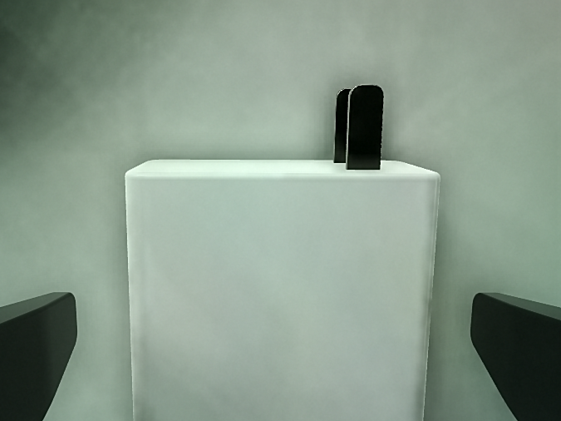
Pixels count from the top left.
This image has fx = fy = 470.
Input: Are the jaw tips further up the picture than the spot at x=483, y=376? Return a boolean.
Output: True
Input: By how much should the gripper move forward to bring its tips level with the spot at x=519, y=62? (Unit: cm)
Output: 1.9 centimetres
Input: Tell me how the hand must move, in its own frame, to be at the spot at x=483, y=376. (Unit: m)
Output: Right 0.054 metres, down 0.024 metres and forward 0.019 metres
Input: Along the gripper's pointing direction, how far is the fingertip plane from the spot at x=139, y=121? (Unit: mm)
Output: 19 millimetres
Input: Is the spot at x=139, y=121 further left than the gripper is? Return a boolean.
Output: True
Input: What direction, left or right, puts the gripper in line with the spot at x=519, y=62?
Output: Right
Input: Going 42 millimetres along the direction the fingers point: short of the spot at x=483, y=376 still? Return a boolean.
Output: False
